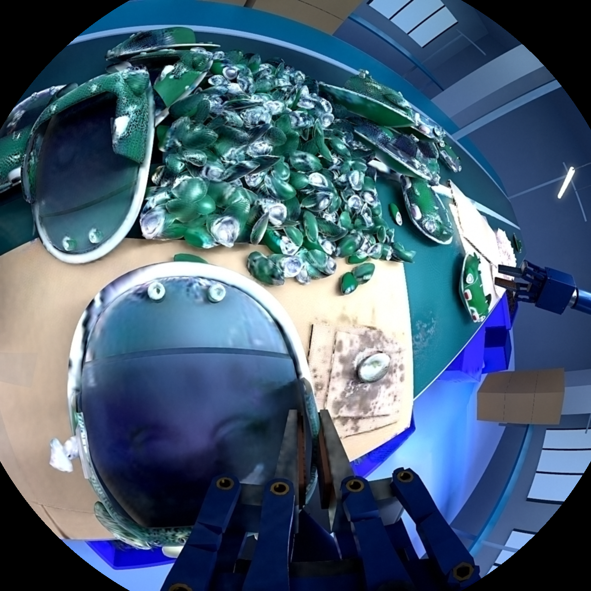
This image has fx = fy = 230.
[request] Using the camera on my hand, how far up or down is the stained cardboard square near column 317, row 355 from where I point? Use a full sentence.
[reply] In the eye-in-hand camera, the up/down gap between the gripper's aim and the stained cardboard square near column 317, row 355 is 6 millimetres up.
[request] Determine if the stained cardboard square near column 317, row 355 is positioned left of the end effector.
[reply] Nope.
[request] Would moving the gripper 250 millimetres in its pointing direction leave it still before the stained cardboard square near column 317, row 355?
[reply] Nope.
